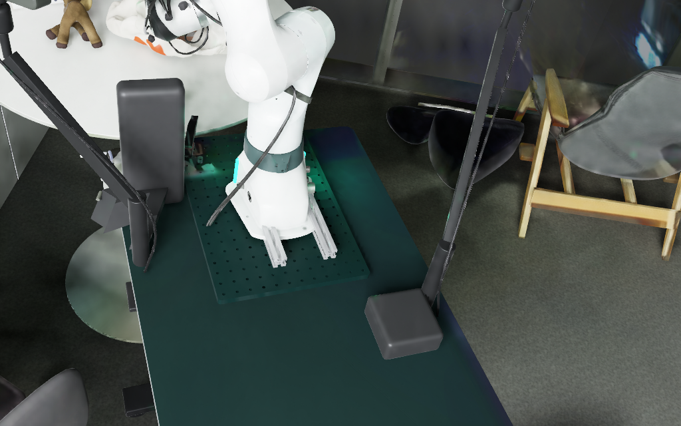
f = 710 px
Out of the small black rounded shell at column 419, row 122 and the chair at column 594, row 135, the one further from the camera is the small black rounded shell.
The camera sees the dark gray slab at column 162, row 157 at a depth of 4 feet.
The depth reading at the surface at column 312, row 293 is 4 feet.
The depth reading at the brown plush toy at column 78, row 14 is 6 feet.
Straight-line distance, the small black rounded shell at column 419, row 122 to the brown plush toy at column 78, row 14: 7 feet.
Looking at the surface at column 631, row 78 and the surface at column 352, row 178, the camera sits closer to the surface at column 352, row 178.
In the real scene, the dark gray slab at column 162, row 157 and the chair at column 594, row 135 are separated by 6 feet, point to point.
